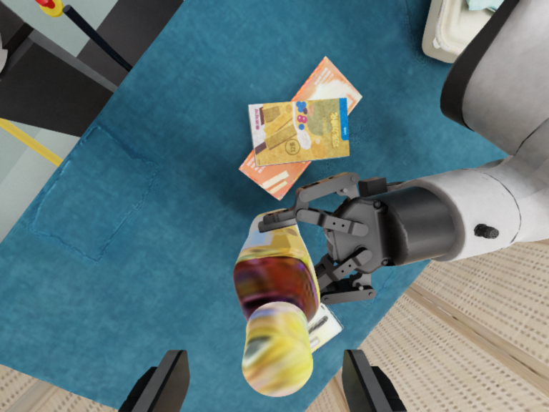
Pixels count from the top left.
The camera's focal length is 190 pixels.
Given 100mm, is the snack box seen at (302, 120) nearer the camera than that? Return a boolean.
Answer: False
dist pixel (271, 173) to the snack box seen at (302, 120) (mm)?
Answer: They're about 93mm apart.
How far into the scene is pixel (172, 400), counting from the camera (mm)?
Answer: Approximately 71mm.
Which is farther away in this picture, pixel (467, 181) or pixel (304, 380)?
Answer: My answer is pixel (467, 181).
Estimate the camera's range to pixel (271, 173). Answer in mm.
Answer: Pixel (271, 173) sits about 311mm away.
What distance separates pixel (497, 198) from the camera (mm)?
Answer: Approximately 156mm.
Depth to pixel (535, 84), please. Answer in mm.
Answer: The depth is 134mm.
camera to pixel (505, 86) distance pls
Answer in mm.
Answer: It's about 148mm away.
